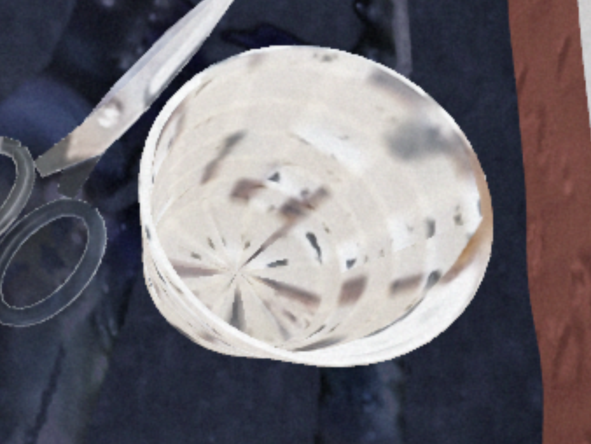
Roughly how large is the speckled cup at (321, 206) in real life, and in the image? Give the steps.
Physical span ≈ 10.8 cm
Edges: (140, 206), (490, 206)
Apparent span = 490 - 140 = 350 px
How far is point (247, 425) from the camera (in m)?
0.428
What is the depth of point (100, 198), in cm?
43.1
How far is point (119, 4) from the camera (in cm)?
47.1
